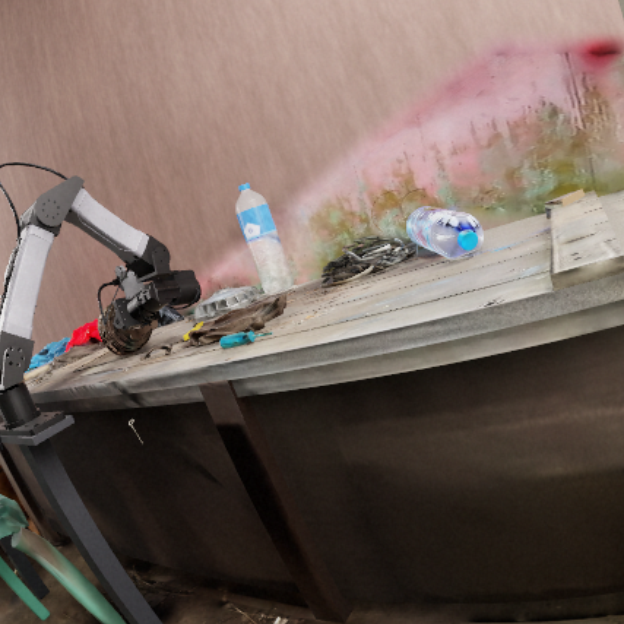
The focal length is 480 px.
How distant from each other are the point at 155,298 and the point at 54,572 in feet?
2.015

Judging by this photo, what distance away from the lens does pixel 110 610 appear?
2.758 feet

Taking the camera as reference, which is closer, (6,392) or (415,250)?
(6,392)

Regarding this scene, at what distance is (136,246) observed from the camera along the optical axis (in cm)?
90.4

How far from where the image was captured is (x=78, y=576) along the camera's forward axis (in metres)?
0.820

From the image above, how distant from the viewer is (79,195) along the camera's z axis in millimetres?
810

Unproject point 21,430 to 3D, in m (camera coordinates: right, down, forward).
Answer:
(-0.441, 0.188, 0.630)

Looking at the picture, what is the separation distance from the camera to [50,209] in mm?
747

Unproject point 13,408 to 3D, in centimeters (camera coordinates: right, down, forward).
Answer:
(-47.3, 16.2, 65.9)

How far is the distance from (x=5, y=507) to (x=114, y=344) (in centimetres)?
46.8

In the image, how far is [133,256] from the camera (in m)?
0.910

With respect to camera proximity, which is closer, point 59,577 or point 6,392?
point 6,392

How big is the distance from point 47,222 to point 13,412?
0.324 metres

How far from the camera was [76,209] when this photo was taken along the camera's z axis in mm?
805

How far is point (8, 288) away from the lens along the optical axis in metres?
0.708

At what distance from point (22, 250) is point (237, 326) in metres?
0.413

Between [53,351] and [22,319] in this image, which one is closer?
[22,319]
